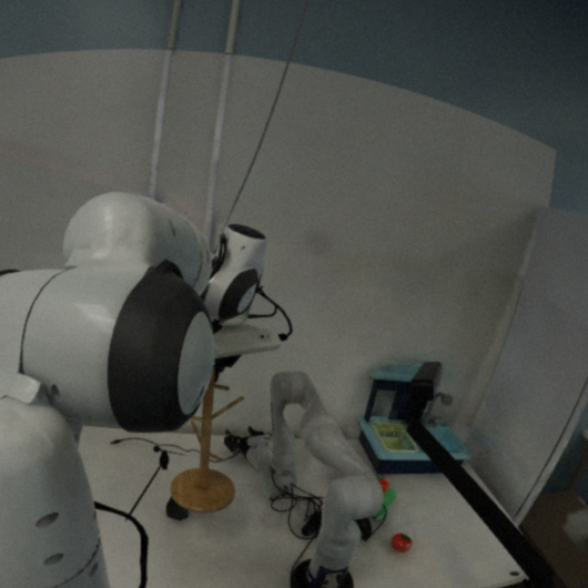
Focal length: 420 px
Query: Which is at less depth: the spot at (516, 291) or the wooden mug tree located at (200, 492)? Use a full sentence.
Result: Out of the spot at (516, 291) and the wooden mug tree located at (200, 492), closest to the camera is the wooden mug tree located at (200, 492).
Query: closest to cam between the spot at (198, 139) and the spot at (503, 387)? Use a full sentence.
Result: Of the spot at (198, 139) and the spot at (503, 387), the camera is closer to the spot at (198, 139).
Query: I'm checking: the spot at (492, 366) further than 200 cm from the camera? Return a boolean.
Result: False
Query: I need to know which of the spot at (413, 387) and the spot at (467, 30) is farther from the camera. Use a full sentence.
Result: In terms of distance to the camera, between the spot at (413, 387) and the spot at (467, 30) the larger belongs to the spot at (467, 30).
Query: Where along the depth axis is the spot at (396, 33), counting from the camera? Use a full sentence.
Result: Relative to the camera, the spot at (396, 33) sits at a depth of 122 cm.
